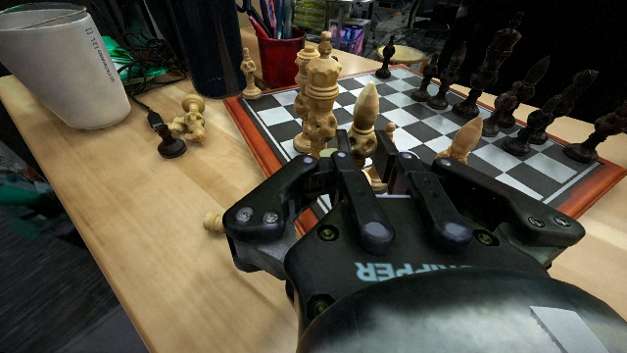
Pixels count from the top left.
With the gripper as reference, the white cup at x=94, y=99 sits to the left.
